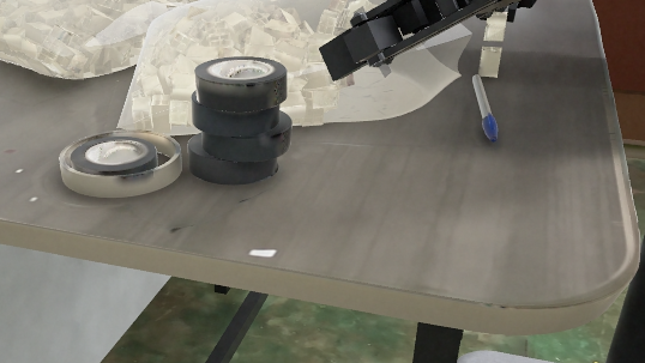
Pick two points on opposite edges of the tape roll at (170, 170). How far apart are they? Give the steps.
True span: about 8.1 cm
Edge pixels: (61, 170), (180, 157)
Apparent span = sqrt((180 - 61)^2 + (170 - 157)^2) = 120 px
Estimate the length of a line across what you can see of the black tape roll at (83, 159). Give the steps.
True span: about 5.9 cm
Edge pixels: (71, 156), (157, 156)
Apparent span = 157 - 71 = 86 px
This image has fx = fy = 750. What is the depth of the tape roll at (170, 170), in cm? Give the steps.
Depth = focal length * true span / apparent span = 750 * 8.1 / 120 = 50.6 cm
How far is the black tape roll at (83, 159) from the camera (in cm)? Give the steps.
Depth = focal length * true span / apparent span = 750 * 5.9 / 86 = 51.5 cm
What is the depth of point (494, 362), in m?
1.137
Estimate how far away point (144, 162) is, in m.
0.505
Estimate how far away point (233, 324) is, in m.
1.369
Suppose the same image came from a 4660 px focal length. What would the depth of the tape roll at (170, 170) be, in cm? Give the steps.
Depth = focal length * true span / apparent span = 4660 * 8.1 / 120 = 314.6 cm
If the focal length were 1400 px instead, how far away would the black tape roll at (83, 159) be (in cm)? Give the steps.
Depth = focal length * true span / apparent span = 1400 * 5.9 / 86 = 96.0 cm
